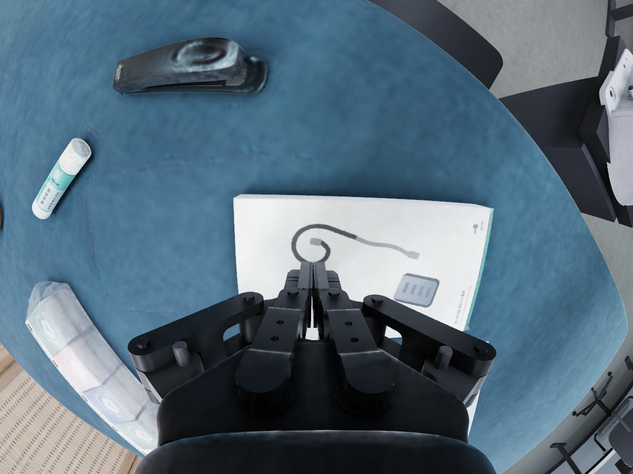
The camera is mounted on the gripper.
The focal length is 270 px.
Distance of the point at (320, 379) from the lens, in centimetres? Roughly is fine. 7cm.
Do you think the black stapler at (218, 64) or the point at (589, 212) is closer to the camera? The black stapler at (218, 64).
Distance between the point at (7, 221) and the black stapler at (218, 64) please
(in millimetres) 358mm.
